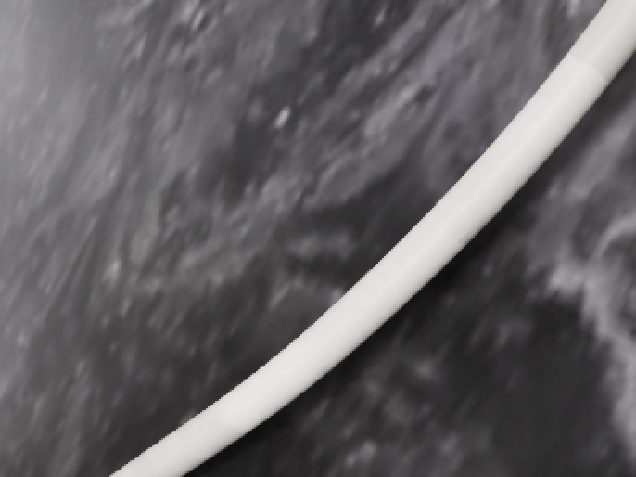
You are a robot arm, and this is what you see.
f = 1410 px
1. distance camera the white power cord @ [425, 251]
Use cm.
24.9 cm.
2. The spot at [91, 355]: more than 20 cm from the lens or not? True or false?
True.
3. What's the range from the camera to the spot at [551, 184], in cm?
26.7 cm.
4. Compute the depth of the spot at [21, 106] in camera coordinates. Use cm.
37.1 cm.
5. Would you say the spot at [95, 99] lies more than 60 cm from where the camera is? True or false?
False.
6. Which is closer: the spot at [108, 65], the spot at [614, 368]?
The spot at [614, 368].
7. How far does the spot at [594, 195] lie from the point of view of this shot, in cm?
26.1 cm.
8. how far the white power cord @ [425, 251] from the spot at [108, 65]
Use cm.
13.5 cm.
